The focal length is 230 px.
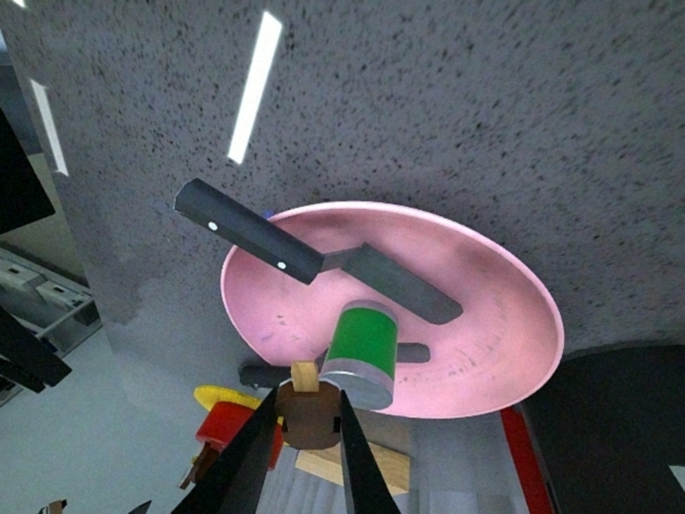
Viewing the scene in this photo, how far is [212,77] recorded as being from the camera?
0.383 feet

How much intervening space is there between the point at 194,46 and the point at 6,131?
0.420 metres

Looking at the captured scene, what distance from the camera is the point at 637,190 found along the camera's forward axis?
101 mm

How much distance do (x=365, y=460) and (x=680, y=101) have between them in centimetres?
16.4

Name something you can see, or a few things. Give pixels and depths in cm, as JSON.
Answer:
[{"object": "tin", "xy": [359, 369], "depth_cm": 13.2}]

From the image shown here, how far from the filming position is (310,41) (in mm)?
98

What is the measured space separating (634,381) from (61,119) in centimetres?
39.5

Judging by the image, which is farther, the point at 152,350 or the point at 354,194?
the point at 152,350

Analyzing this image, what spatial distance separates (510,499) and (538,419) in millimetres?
433

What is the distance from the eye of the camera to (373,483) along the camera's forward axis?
61 millimetres

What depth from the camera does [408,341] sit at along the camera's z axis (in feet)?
0.642

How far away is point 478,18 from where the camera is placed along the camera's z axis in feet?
0.272

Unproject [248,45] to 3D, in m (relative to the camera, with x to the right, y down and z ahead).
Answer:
(-0.043, -0.097, 0.105)

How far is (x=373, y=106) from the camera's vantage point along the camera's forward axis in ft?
0.351

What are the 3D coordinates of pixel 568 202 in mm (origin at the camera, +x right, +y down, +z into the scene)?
(109, -26, 110)

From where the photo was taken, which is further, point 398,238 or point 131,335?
point 131,335

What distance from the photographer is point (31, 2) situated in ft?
0.384

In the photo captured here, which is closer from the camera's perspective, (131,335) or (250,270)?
(250,270)
